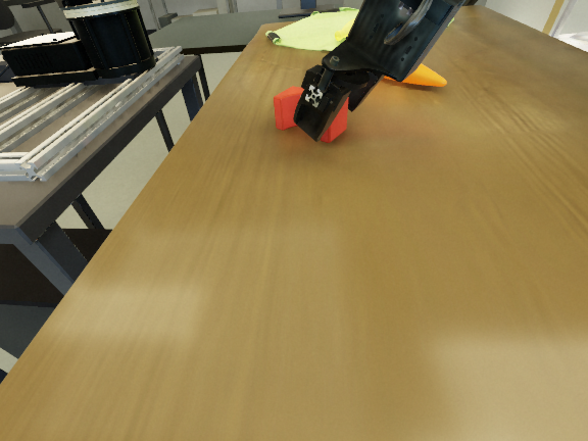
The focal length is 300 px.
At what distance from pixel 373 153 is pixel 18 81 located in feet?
1.691

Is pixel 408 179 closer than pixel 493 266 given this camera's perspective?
No

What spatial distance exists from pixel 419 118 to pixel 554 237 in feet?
0.496

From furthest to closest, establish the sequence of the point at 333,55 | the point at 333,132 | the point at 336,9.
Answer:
the point at 336,9
the point at 333,132
the point at 333,55

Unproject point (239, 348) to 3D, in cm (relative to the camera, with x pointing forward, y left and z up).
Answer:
(13.0, 2.4, -5.6)

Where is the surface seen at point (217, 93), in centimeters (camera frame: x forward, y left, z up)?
(36.4, 9.4, 15.5)

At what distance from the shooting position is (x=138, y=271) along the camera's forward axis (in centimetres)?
16.4

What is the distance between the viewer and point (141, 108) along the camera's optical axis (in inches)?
15.08

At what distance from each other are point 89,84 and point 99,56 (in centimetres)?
5.0

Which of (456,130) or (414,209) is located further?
(456,130)

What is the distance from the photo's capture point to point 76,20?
14.54 inches

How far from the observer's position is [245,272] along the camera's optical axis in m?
0.160

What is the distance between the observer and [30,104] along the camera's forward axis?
0.419m

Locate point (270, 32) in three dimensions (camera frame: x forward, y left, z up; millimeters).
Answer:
(548, 46, 342)

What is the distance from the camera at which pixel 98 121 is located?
337mm

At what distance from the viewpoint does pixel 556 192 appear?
0.196m

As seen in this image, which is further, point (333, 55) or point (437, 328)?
point (333, 55)

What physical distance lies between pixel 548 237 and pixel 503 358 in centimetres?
8.3

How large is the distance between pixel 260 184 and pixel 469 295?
0.466ft

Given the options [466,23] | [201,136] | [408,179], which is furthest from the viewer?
[466,23]

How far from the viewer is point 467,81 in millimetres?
337

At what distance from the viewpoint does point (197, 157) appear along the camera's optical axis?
0.253 metres

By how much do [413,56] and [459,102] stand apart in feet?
0.480
